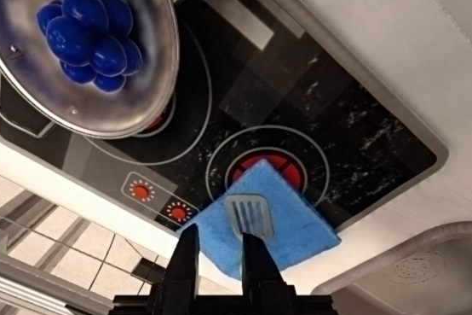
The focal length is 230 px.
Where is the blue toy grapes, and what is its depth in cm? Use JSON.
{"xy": [67, 25], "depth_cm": 9.5}
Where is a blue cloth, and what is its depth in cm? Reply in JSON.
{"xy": [307, 225], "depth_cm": 18.4}
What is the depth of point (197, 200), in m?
0.191
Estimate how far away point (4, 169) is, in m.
0.203
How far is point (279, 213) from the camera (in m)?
0.179
